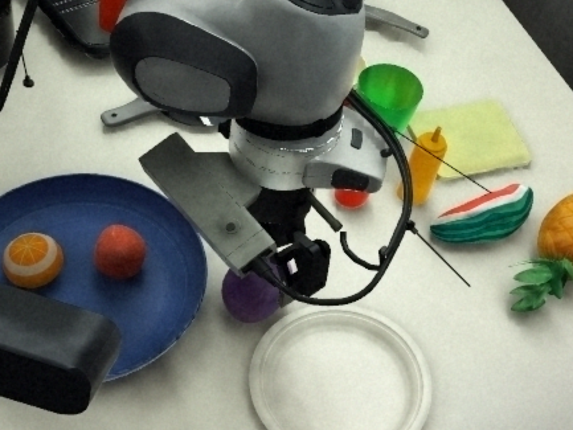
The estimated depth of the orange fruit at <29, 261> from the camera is 34.6 in.
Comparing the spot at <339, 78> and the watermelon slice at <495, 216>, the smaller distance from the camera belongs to the spot at <339, 78>.
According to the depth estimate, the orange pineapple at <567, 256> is 37.5 in from the camera.
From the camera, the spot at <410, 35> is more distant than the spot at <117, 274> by 13.1 in.
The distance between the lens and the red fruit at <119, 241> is 35.0 in.
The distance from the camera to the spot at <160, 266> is 36.9 in.
